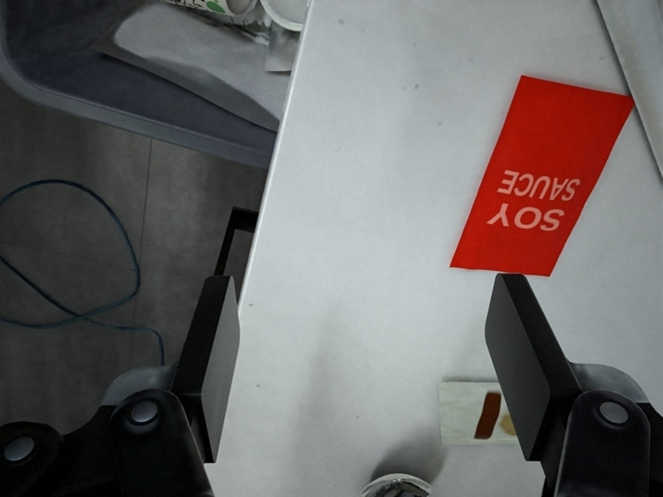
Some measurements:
The red packet located at (x=541, y=118) has a depth from the camera of 202 mm.
Seen from the camera, pixel (x=274, y=372) lies at a depth of 281 mm.
The distance from the camera to pixel (x=320, y=278) is 247 mm.
Pixel (x=336, y=296) appears at a camera distance of 254 mm.
The camera sees pixel (x=166, y=22) at a depth of 647 mm.
In the depth comparison of pixel (x=83, y=201) and pixel (x=495, y=307), the closer one is pixel (x=495, y=307).
The scene depth at pixel (x=358, y=442) is 315 mm.
